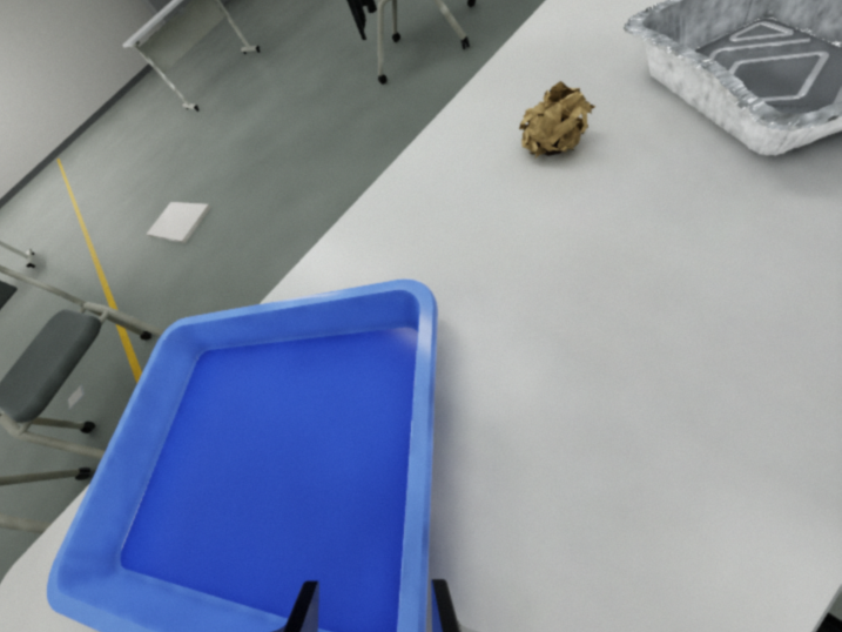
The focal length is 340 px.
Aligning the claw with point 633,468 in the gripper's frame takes 15.9 centimetres right and 3.4 centimetres up.
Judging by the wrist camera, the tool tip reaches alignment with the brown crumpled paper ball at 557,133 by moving up.
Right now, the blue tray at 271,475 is 20.4 centimetres from the gripper tips.
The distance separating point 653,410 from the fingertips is 20.5 centimetres.
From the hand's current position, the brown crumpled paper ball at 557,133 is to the right.
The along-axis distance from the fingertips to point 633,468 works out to 6.8 centimetres.
